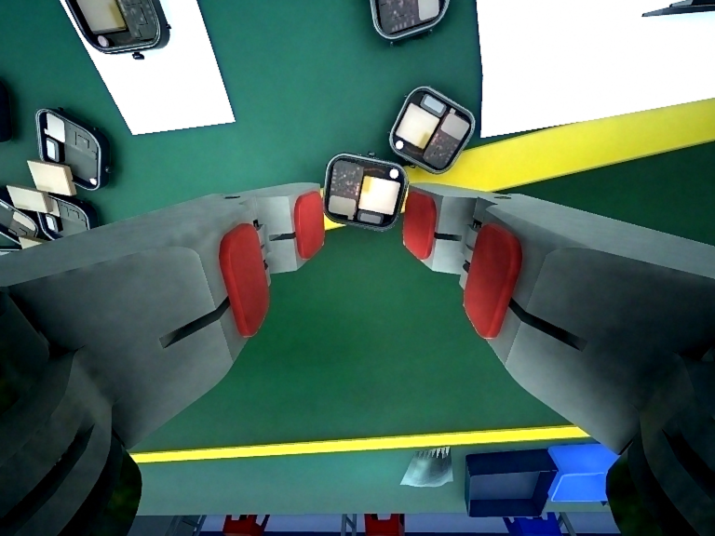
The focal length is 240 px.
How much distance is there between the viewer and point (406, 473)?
1.429ft

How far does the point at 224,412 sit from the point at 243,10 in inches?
17.51

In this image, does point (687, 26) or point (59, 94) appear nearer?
point (687, 26)

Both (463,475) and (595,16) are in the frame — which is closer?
(595,16)

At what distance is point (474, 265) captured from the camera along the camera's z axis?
0.245 feet

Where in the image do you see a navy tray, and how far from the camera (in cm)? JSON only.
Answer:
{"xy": [500, 493], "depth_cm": 46.0}

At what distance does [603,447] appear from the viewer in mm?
342

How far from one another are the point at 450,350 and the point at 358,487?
43.3 cm

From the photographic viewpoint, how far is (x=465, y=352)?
26.2cm

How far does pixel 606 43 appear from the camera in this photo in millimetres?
124

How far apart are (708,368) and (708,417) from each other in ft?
0.035

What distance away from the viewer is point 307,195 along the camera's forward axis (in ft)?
0.363

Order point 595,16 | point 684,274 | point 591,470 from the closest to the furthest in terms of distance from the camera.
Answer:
point 684,274 → point 595,16 → point 591,470

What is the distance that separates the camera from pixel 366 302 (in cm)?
23.3

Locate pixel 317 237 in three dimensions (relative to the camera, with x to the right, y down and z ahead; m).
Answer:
(-0.021, -0.016, 0.128)

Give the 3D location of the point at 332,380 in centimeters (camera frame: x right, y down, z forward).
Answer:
(-3.1, 14.1, 30.2)

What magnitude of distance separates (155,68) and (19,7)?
71 mm

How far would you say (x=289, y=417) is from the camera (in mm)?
358
